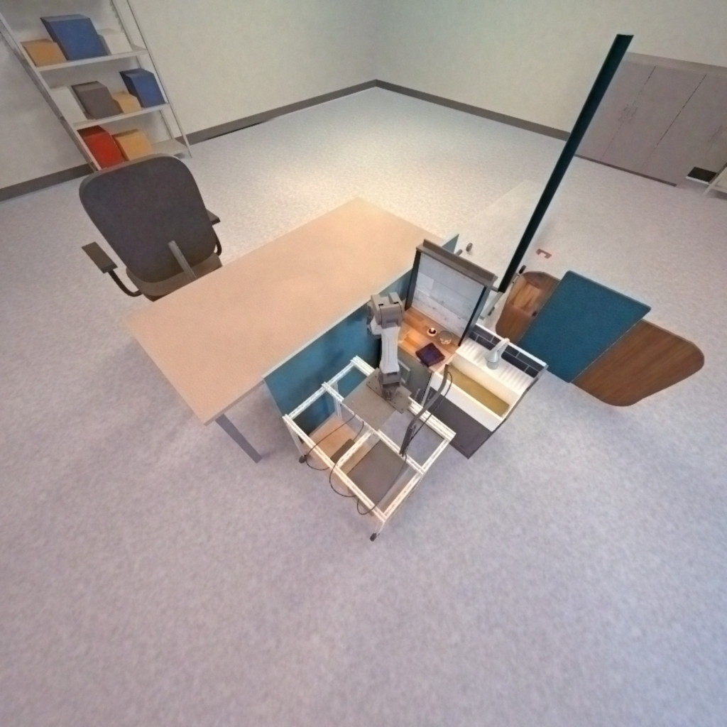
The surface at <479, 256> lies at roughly 2.7 m from the camera.
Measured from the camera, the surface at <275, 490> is 1.5 m away.
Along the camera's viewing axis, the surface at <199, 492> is 1.5 m out.
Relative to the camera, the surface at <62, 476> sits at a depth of 1.6 m.
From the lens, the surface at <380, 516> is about 1.0 m away.
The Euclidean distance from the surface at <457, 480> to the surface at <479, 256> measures 2.0 m.
